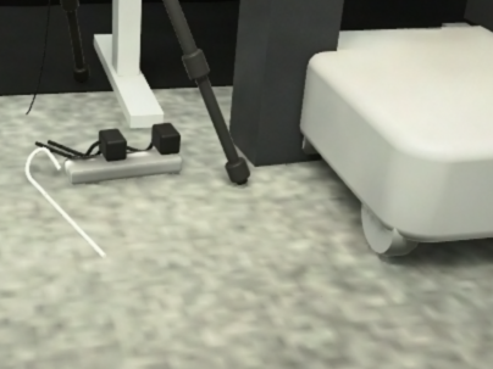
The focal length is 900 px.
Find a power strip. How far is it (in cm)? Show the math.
Pixel: (125, 161)
Edges: (64, 160), (180, 146)
Apparent size = √((180 − 64)² + (160 − 146)²) = 117 px
Physical size ≈ 21.7 cm
Depth = focal length × physical size / apparent size = 900 × 21.7 / 117 = 166.9 cm
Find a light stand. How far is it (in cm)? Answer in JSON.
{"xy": [237, 167], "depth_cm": 162.5}
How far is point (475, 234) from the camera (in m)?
1.378
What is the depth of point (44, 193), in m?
1.593
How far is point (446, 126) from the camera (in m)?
1.361
